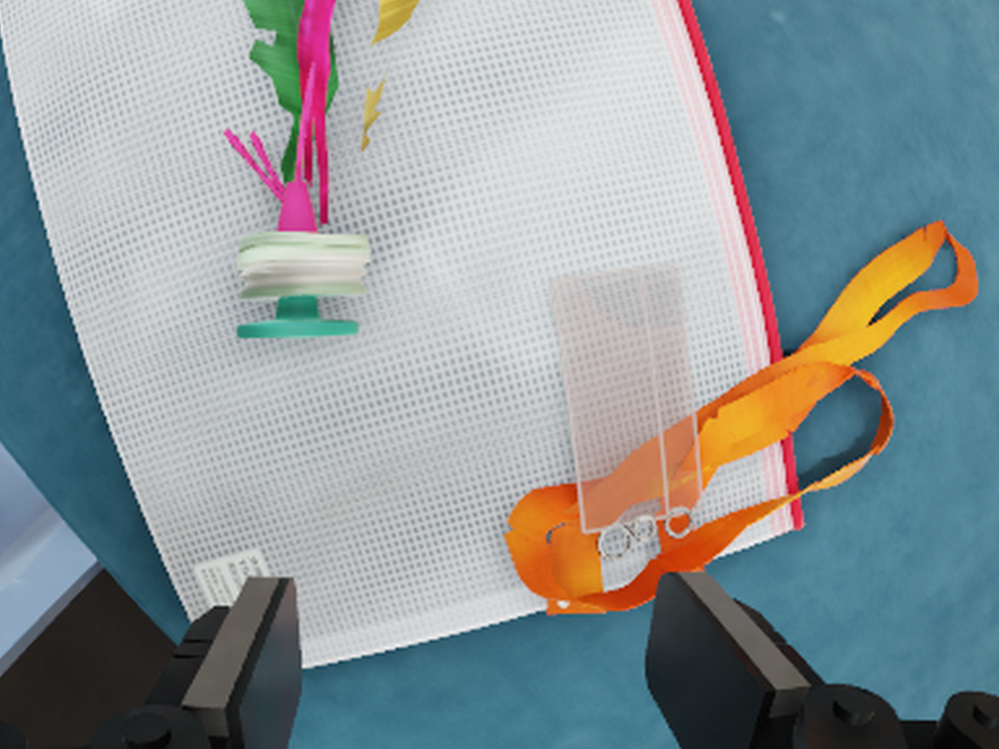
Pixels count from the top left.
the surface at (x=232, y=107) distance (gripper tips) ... 189 millimetres
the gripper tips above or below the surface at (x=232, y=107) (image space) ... below
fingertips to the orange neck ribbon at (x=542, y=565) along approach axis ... 120 millimetres
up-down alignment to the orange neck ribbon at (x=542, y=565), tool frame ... down: 43 millimetres
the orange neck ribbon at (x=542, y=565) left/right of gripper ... right
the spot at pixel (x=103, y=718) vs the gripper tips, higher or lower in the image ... lower
